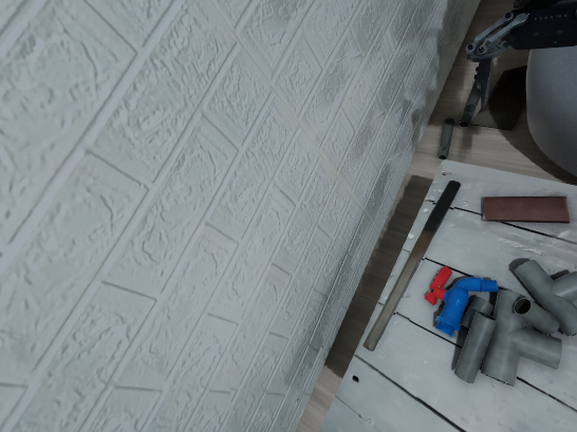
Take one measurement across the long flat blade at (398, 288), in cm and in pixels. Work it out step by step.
Real span ~ 27.9 cm
Endpoints: (366, 349), (455, 181)
Span in the image = sqrt((455 - 366)**2 + (349 - 181)**2) = 190 px
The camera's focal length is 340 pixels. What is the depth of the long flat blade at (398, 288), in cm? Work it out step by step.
Distance = focal length * real span / span in the image = 340 * 27.9 / 190 = 49.9 cm
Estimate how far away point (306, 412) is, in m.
0.702
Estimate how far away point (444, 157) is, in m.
0.822
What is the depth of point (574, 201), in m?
0.432
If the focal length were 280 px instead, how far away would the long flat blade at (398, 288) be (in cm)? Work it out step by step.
Distance = focal length * real span / span in the image = 280 * 27.9 / 190 = 41.1 cm
